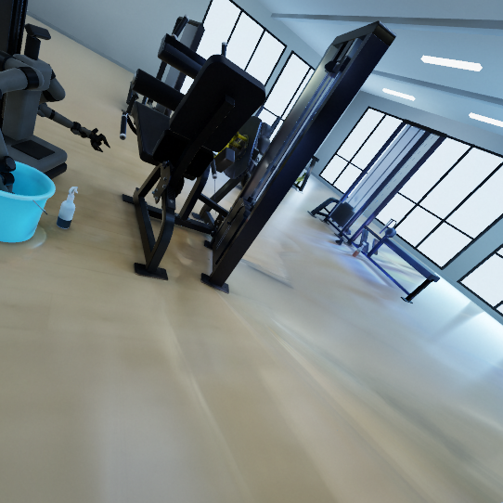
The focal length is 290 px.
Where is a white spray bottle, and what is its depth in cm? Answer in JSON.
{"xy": [69, 208], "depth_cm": 154.5}
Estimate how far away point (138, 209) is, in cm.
208.3
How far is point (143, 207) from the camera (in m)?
2.067
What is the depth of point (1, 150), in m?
1.221
